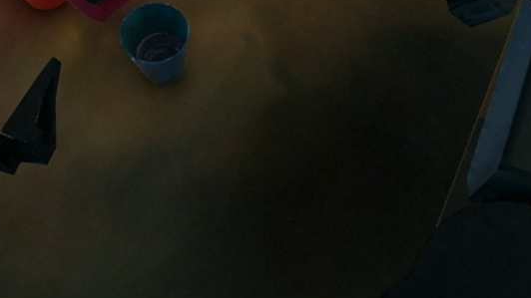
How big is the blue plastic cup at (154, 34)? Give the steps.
True size ~ 9.4 cm
Edge pixels: (154, 2), (154, 81)
Apparent size = 81 - 2 = 79 px
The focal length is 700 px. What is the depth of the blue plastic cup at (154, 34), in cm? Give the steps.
Distance = focal length * true size / apparent size = 700 * 9.4 / 79 = 83.3 cm
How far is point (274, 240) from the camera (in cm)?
77.0
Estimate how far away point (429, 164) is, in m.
0.81
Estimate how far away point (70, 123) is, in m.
0.82
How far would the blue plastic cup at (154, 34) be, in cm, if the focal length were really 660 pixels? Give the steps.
Distance = focal length * true size / apparent size = 660 * 9.4 / 79 = 78.5 cm
